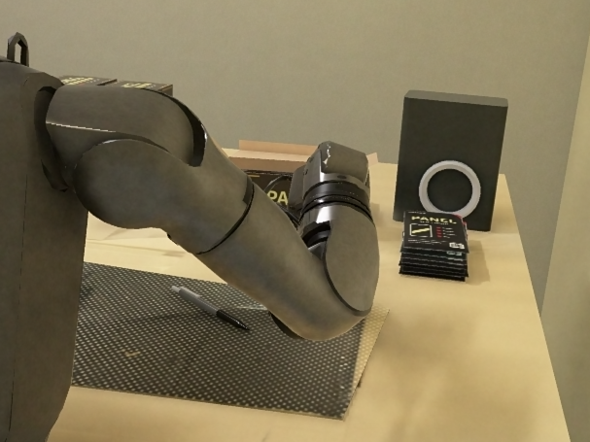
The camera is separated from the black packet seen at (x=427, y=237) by 1024 mm.
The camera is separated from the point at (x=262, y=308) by 871 mm.
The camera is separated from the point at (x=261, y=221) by 515 mm.
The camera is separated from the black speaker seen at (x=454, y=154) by 1173 mm.
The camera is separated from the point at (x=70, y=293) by 516 mm.
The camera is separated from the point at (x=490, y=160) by 1162 mm.
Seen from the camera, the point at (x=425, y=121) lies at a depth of 1170 mm.
